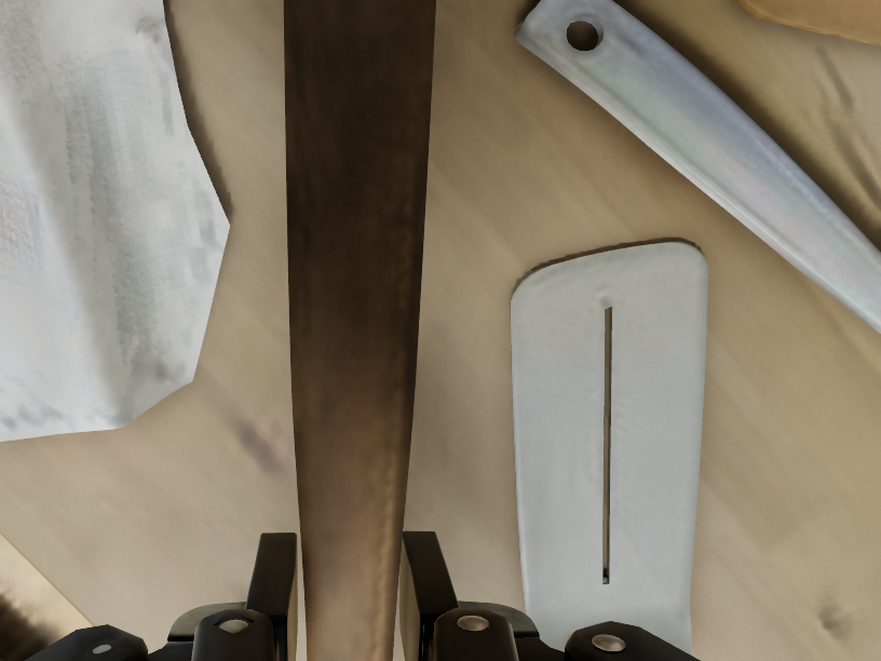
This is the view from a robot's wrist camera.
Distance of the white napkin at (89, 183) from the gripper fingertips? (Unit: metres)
0.154m.
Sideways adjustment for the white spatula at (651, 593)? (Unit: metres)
0.108m to the right.
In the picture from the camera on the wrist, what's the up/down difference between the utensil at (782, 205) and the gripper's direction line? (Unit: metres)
0.072m up.
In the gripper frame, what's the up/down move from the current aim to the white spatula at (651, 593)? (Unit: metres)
0.061m down.
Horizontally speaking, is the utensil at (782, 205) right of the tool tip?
Yes.
